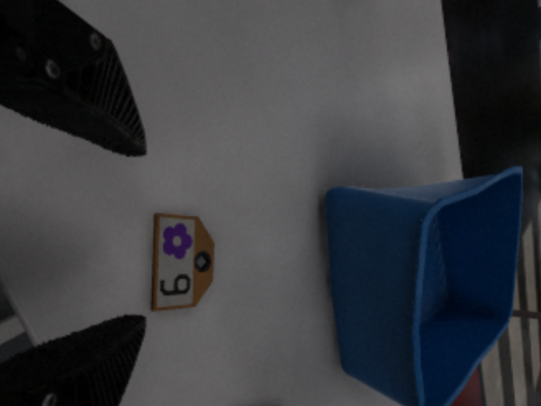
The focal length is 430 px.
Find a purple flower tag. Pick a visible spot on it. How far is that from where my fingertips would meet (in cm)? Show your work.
Where the fingertips would meet: at (146, 235), depth: about 20.1 cm
Purple flower tag: at (190, 279), depth: about 25.5 cm
Forward = object depth - fingertip depth = 25.5 - 20.1 = 5.4 cm
Right of the fingertips: about 0.7 cm
Down from the fingertips: about 2.5 cm
Total distance = sqrt(forward^2 + right^2 + down^2) = sqrt(5.4^2 + 0.7^2 + 2.5^2) = 6.0 cm
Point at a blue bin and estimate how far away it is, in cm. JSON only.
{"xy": [432, 302], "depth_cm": 55.6}
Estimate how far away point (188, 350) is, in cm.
25.9
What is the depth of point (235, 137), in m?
0.28
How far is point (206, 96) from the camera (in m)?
0.27
